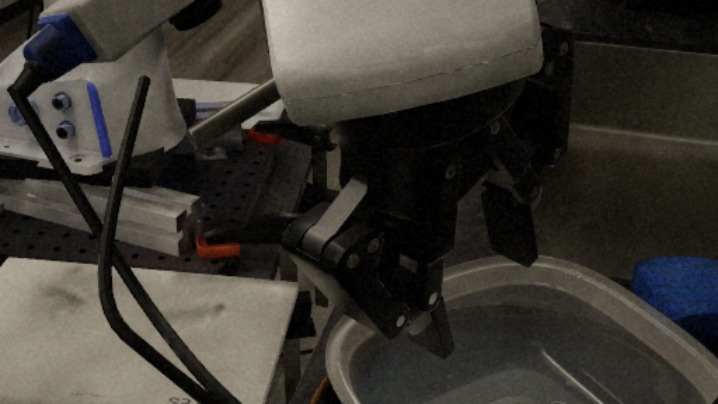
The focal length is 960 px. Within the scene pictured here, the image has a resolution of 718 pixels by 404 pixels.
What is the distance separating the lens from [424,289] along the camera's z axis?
0.36 metres

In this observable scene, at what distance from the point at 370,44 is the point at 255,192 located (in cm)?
80.4

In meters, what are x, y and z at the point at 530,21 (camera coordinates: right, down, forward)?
(0.039, -0.041, 0.218)

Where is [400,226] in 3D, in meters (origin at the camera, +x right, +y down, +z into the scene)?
(0.016, 0.009, 0.360)

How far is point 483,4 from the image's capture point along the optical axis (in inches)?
8.63

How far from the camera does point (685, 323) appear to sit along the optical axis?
2.003ft

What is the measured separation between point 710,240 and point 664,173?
0.14 m

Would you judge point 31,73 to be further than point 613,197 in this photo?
No

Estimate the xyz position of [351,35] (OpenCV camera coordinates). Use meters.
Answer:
(-0.002, -0.039, 0.223)

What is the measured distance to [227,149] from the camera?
1.09 m

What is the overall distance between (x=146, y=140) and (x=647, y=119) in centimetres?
61.0

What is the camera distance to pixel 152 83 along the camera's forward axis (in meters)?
0.93

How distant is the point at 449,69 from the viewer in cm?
22.1

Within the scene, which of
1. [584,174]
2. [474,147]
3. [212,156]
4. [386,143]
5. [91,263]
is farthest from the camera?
[584,174]

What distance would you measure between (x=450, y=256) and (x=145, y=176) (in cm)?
35.0

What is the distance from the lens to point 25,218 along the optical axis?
95.1cm

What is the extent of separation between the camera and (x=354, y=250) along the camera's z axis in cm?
31.6

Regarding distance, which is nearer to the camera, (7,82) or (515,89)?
(515,89)

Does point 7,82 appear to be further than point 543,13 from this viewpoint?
No

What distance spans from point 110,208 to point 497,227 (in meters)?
0.21

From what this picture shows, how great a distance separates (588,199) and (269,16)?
901 millimetres

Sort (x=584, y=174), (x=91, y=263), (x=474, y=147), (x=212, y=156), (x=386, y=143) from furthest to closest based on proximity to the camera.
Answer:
(x=584, y=174), (x=212, y=156), (x=91, y=263), (x=474, y=147), (x=386, y=143)

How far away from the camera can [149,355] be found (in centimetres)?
23.9
